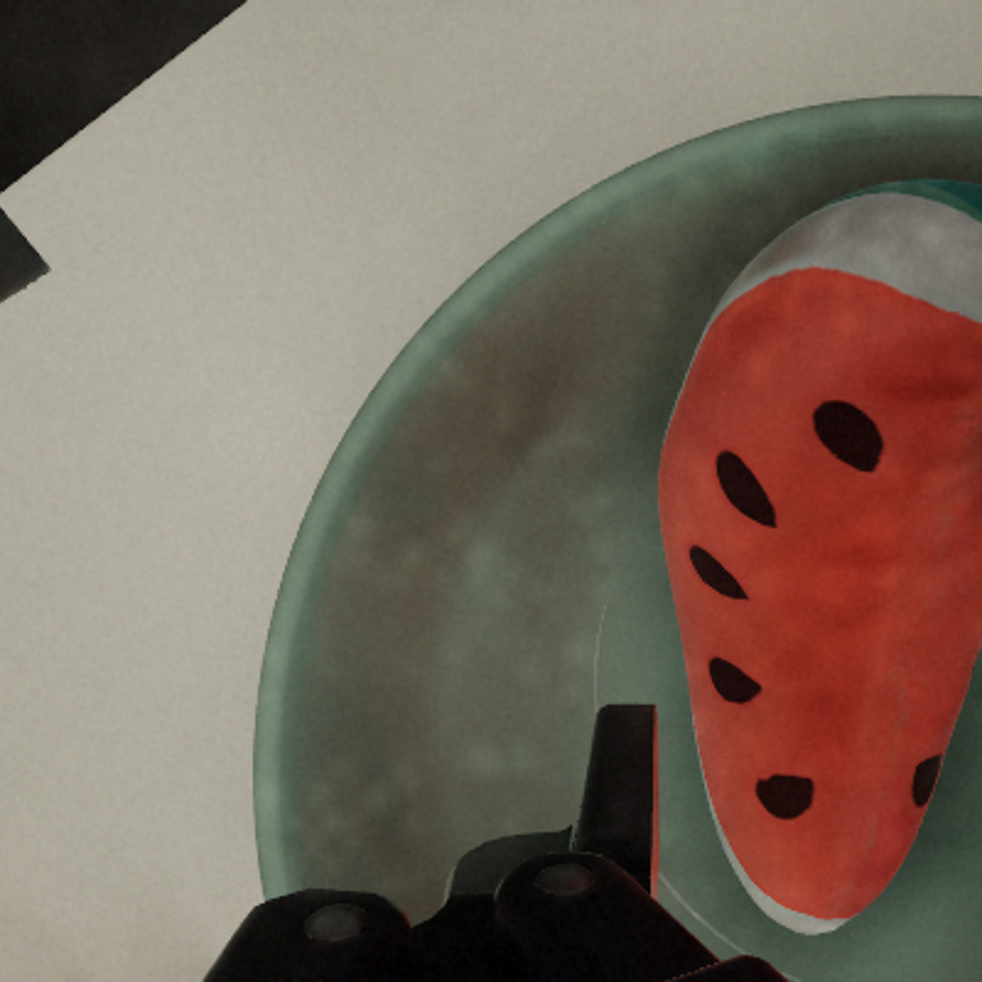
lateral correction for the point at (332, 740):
left
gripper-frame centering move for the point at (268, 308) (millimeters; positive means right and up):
-110, 39
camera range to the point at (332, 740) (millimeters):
183
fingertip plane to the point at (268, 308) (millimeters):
108
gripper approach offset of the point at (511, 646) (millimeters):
53
